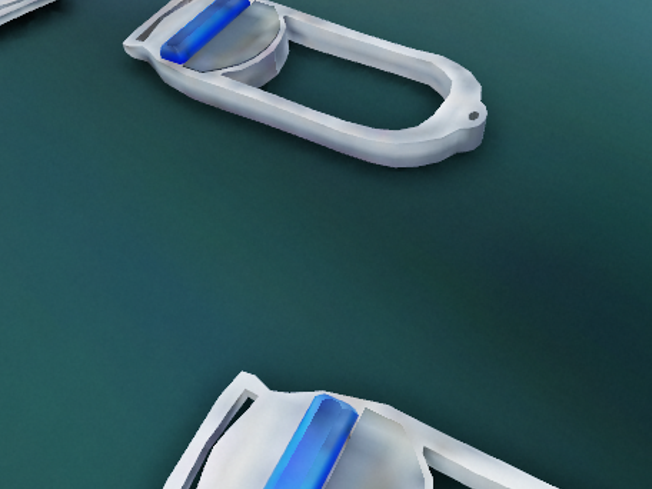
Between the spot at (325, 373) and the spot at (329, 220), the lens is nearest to the spot at (325, 373).
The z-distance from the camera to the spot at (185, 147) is 24.2 centimeters.
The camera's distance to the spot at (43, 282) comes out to 20.5 centimeters.
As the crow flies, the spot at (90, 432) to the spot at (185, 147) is 11.5 centimeters.
